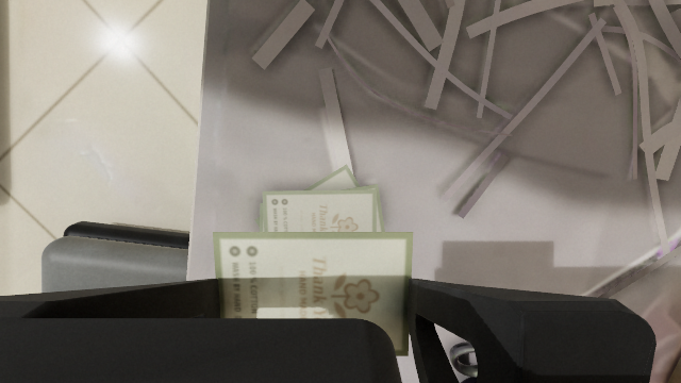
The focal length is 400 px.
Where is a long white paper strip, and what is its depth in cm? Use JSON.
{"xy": [341, 143], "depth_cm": 22.9}
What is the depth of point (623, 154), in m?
0.234
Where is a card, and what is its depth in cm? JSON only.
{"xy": [381, 223], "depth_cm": 23.3}
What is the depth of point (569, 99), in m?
0.227
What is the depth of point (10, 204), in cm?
93.3
